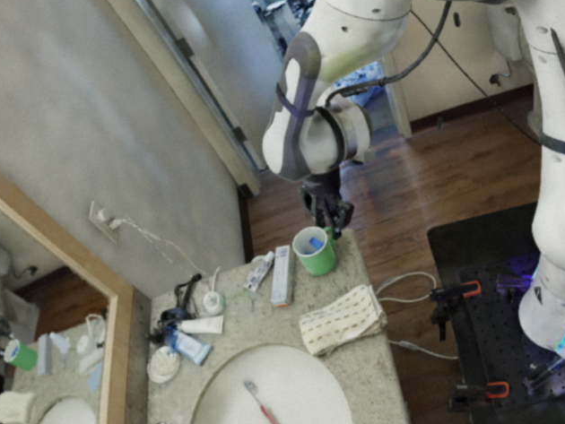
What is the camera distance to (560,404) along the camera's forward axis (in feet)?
1.910

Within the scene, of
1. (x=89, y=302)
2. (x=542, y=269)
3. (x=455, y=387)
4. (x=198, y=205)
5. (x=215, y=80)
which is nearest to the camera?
(x=542, y=269)

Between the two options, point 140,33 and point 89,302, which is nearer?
point 89,302

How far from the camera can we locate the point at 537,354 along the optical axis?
0.649 metres

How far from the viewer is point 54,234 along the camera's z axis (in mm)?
773

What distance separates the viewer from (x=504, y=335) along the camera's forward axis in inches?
27.53

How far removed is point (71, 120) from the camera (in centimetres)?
102.5

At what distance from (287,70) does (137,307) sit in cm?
71.1

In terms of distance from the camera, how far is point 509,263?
31.12 inches

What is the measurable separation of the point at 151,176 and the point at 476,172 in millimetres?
1577

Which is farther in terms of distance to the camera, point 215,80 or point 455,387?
point 215,80

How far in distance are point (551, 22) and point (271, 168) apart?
448mm

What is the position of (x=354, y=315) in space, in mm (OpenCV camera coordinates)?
(139, 191, 769)

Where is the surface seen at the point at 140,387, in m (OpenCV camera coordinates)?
(-0.318, 0.391, 0.840)

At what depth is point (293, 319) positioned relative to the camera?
85.7 cm

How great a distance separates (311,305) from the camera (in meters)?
0.865

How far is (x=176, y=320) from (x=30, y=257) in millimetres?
367
